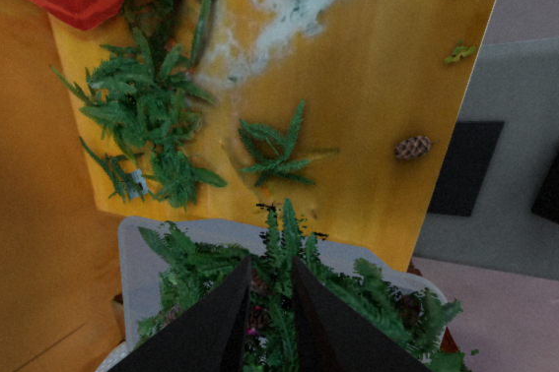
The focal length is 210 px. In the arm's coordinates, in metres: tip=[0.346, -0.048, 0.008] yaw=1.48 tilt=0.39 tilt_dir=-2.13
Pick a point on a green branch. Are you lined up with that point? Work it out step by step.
Green branch: pixel (275, 165)
Spot straight below the gripper: (278, 254)
Error right in the image ≈ -0.058 m
Error up in the image ≈ 0.033 m
Image right, in the arm's axes = (cos(yaw), sin(yaw)) = (cos(1.48), sin(1.48)) = (0.091, 0.996)
Image up, in the arm's axes = (-sin(yaw), cos(yaw)) = (-0.996, 0.091)
Move = error right × image right + error up × image up = -0.058 × (0.091, 0.996) + 0.033 × (-0.996, 0.091) = (-0.038, -0.055) m
Goal = tip + move = (0.346, -0.048) + (-0.038, -0.055) = (0.308, -0.103) m
Distance to move = √((-0.038)² + (-0.055)²) = 0.067 m
Lined up (within 0.02 m)? 0.067 ≥ 0.02, so no
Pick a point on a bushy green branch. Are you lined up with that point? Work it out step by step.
Bushy green branch: pixel (180, 162)
Spot straight below the gripper: (278, 254)
Error right in the image ≈ -0.206 m
Error up in the image ≈ 0.032 m
Image right, in the arm's axes = (cos(yaw), sin(yaw)) = (cos(1.48), sin(1.48)) = (0.091, 0.996)
Image up, in the arm's axes = (-sin(yaw), cos(yaw)) = (-0.996, 0.091)
Move = error right × image right + error up × image up = -0.206 × (0.091, 0.996) + 0.032 × (-0.996, 0.091) = (-0.051, -0.202) m
Goal = tip + move = (0.346, -0.048) + (-0.051, -0.202) = (0.295, -0.250) m
Distance to move = √((-0.051)² + (-0.202)²) = 0.208 m
Lined up (within 0.02 m)? 0.208 ≥ 0.02, so no
